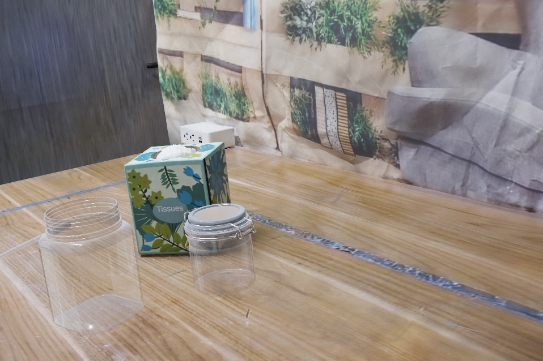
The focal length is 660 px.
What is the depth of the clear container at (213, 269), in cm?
81.2
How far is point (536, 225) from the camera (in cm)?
88.4
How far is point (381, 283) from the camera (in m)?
0.758
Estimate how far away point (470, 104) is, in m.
1.006
